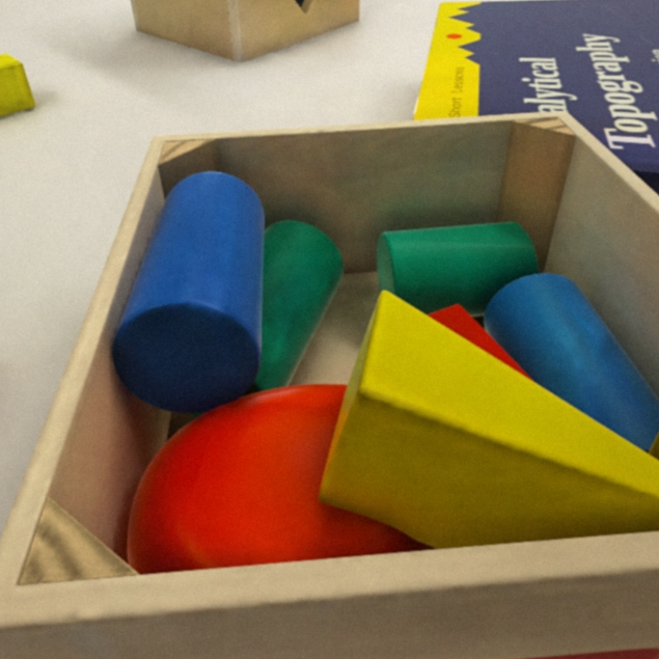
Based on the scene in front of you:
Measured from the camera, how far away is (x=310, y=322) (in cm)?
16.4

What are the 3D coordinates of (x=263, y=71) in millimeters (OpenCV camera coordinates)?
(-47, -182, 367)

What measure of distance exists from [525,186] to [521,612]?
0.436 ft

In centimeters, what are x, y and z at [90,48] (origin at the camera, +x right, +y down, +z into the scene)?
(-19.3, -22.7, 41.0)

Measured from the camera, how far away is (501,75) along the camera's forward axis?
23.7 cm

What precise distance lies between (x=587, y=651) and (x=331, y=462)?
4.3 centimetres

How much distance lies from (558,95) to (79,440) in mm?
215

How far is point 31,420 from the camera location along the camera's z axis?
16.9cm

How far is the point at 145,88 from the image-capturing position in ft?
1.137

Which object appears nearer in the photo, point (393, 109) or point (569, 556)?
point (569, 556)

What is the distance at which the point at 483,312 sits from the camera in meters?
0.182

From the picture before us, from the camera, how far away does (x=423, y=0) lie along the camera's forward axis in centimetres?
49.8

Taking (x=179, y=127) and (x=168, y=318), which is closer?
(x=168, y=318)

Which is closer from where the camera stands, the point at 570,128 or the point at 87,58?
the point at 570,128

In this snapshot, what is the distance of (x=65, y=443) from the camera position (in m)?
0.092

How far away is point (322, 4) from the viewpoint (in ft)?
1.336

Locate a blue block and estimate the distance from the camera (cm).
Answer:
(211,246), 12.2 cm

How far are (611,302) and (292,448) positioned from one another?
0.333 feet
